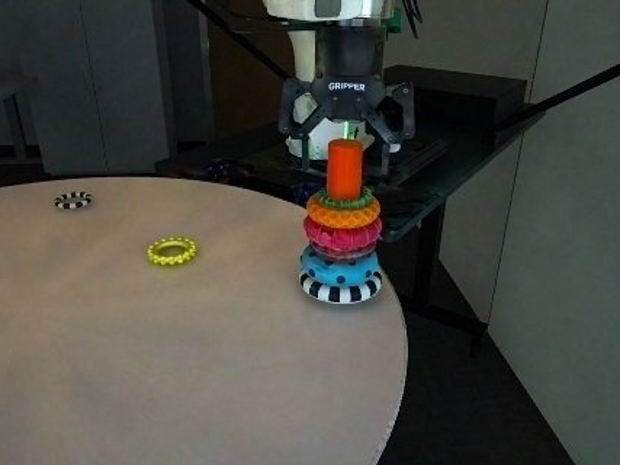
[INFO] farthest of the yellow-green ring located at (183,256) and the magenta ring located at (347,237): the yellow-green ring
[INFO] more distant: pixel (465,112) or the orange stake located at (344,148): pixel (465,112)
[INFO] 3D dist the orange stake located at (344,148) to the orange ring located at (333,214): 8 cm
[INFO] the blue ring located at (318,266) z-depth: 66 cm
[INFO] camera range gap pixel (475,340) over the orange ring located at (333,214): 154 cm
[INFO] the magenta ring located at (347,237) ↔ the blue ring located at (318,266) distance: 6 cm
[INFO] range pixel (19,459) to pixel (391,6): 54 cm
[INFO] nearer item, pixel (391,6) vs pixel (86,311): pixel (391,6)
